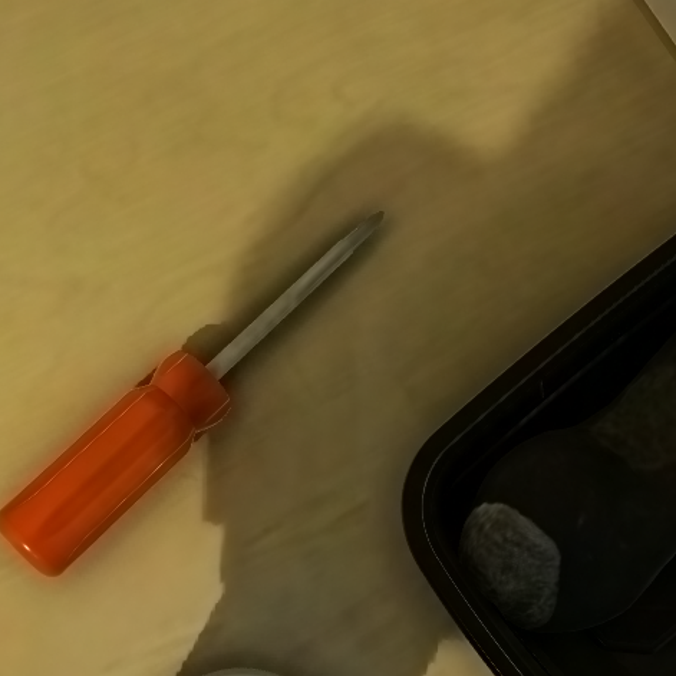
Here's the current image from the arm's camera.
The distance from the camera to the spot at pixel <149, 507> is 10.6 inches.
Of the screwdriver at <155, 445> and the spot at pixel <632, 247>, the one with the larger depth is the spot at pixel <632, 247>.
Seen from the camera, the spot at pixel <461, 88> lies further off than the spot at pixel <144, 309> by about 1.9 inches.
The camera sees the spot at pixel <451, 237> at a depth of 12.6 inches.
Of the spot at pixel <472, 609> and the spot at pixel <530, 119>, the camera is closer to the spot at pixel <472, 609>.
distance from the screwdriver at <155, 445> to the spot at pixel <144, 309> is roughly 2.6 inches
